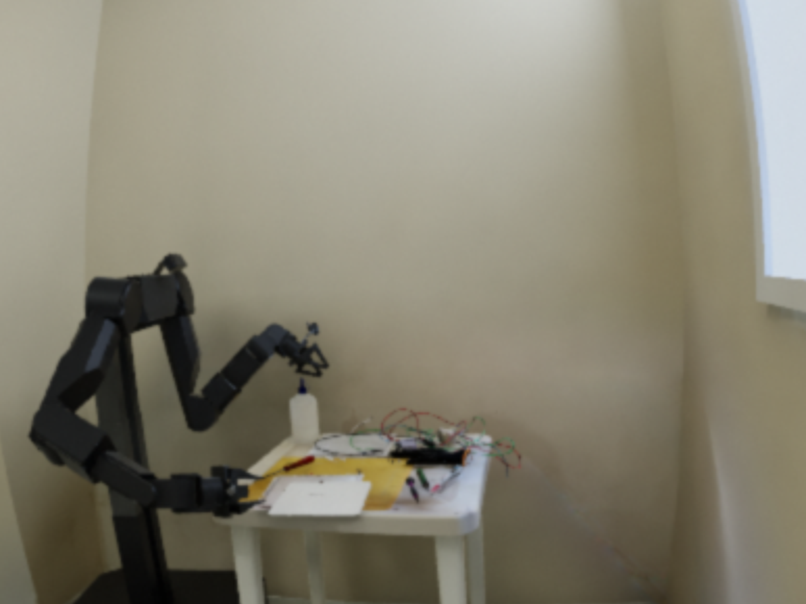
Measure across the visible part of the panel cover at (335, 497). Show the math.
Physical size ≈ 18.9 cm
Edges: (279, 499), (366, 496)
Size in pixels = √((366 − 279)² + (499 − 496)²) = 87 px
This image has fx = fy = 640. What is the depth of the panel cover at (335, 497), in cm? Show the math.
Distance from the camera = focal length × physical size / size in pixels = 640 × 18.9 / 87 = 139.0 cm
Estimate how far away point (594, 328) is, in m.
1.836
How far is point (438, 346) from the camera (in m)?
1.944
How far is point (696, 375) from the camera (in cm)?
163.3
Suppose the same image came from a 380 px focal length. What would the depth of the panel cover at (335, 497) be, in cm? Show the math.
Distance from the camera = focal length × physical size / size in pixels = 380 × 18.9 / 87 = 82.6 cm
